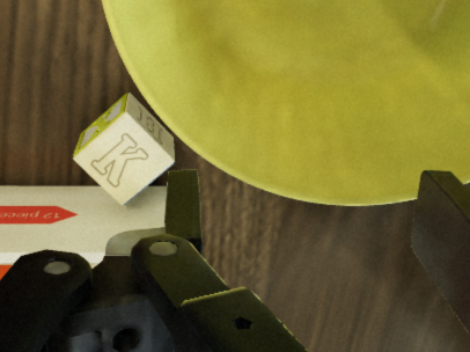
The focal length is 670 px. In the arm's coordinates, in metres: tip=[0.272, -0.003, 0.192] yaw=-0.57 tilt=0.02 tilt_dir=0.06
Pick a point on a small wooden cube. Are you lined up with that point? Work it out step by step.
Small wooden cube: at (107, 156)
Spot straight below the gripper: (251, 99)
Error right in the image ≈ -0.056 m
Error up in the image ≈ -0.023 m
Image right, in the arm's axes = (cos(yaw), sin(yaw)) = (cos(-0.57), sin(-0.57)) = (0.842, -0.540)
Image up, in the arm's axes = (-sin(yaw), cos(yaw)) = (0.540, 0.842)
Move = error right * image right + error up * image up = -0.056 * (0.842, -0.540) + (-0.023) * (0.540, 0.842) = (-0.060, 0.011) m
Goal = tip + move = (0.272, -0.003) + (-0.060, 0.011) = (0.212, 0.008) m
Distance to move = sqrt((-0.060)^2 + 0.011^2) = 0.061 m
Lined up (within 0.02 m)? 0.061 >= 0.02, so no
